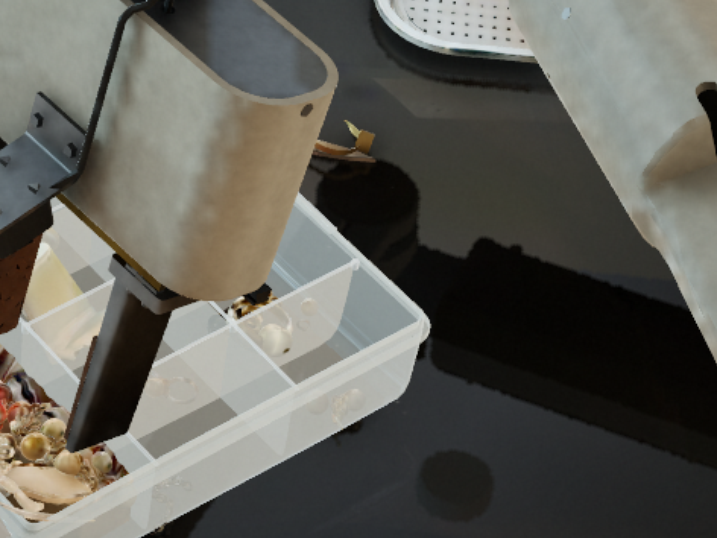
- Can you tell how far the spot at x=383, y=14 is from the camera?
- Around 154 centimetres.
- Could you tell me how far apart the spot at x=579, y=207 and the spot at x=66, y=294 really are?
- I'd say 23 centimetres.
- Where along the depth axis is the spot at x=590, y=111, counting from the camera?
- I'd estimate 90 centimetres.
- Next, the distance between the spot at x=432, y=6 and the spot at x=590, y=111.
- My estimate is 66 centimetres.
